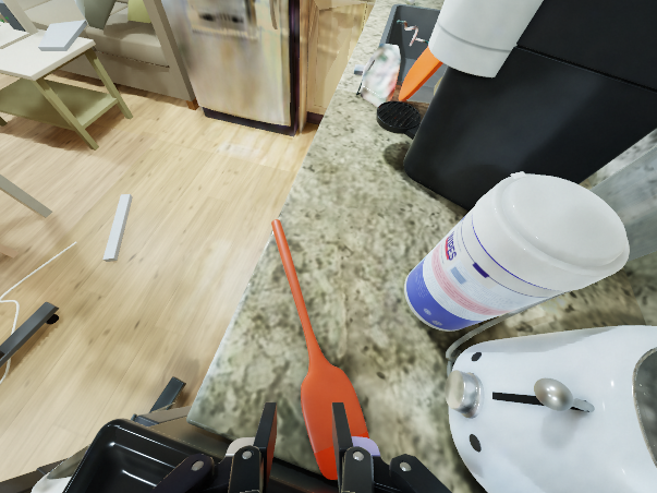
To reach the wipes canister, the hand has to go right.
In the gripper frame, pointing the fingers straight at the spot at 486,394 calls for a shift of 17.5 centimetres right and 3.4 centimetres down.
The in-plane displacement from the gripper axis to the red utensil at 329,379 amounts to 2.9 centimetres right and 5.4 centimetres down.
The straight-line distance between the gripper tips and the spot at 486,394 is 19.9 centimetres.
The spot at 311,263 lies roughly 26.0 centimetres from the fingertips.
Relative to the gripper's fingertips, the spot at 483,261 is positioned 16.0 centimetres right, 9.5 centimetres up and 6.6 centimetres forward.
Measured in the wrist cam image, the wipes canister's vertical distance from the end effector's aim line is 9.9 centimetres up.
